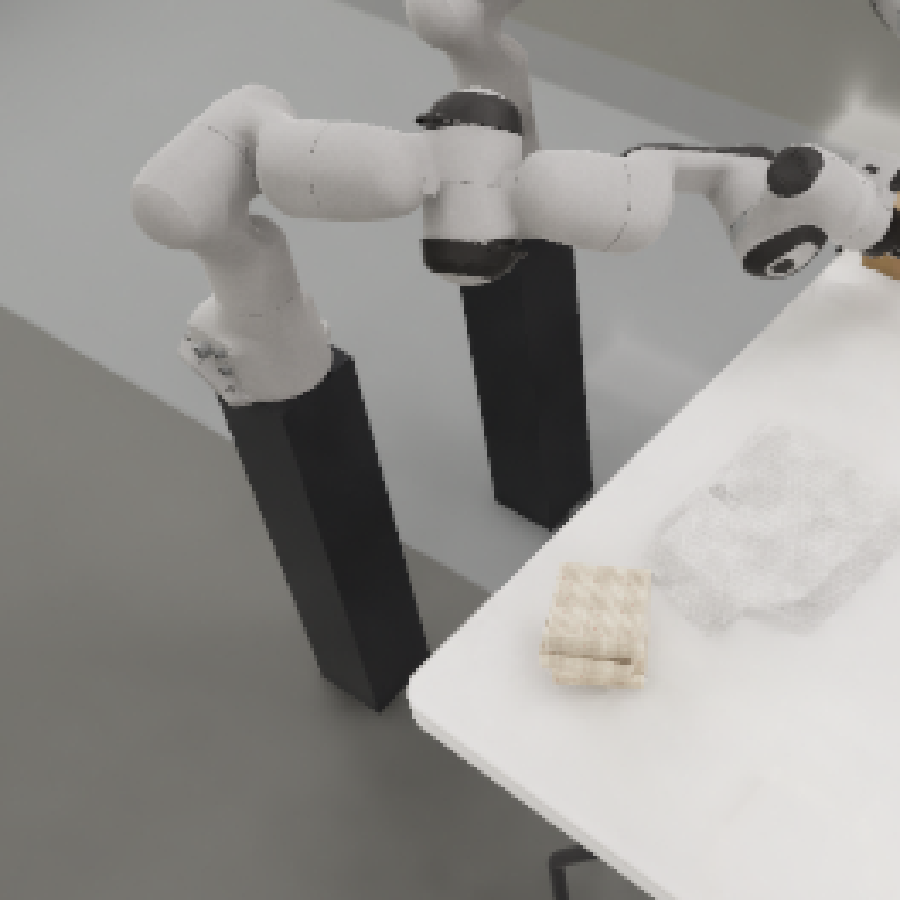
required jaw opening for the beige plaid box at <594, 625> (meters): 0.10
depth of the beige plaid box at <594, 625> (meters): 1.46
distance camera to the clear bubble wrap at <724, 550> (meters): 1.63
